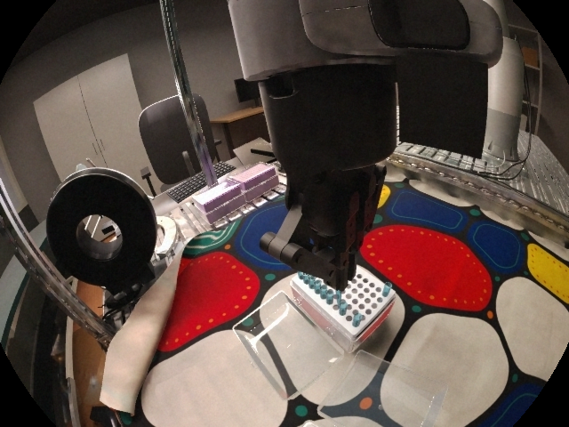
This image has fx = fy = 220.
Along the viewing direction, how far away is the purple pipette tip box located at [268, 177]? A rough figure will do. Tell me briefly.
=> The purple pipette tip box located at [268, 177] lies at roughly 59 cm from the camera.
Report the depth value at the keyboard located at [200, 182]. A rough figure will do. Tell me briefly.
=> Looking through the camera, the keyboard located at [200, 182] is about 77 cm away.
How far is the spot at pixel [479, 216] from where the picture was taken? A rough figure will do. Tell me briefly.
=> The camera is separated from the spot at pixel [479, 216] by 36 cm.
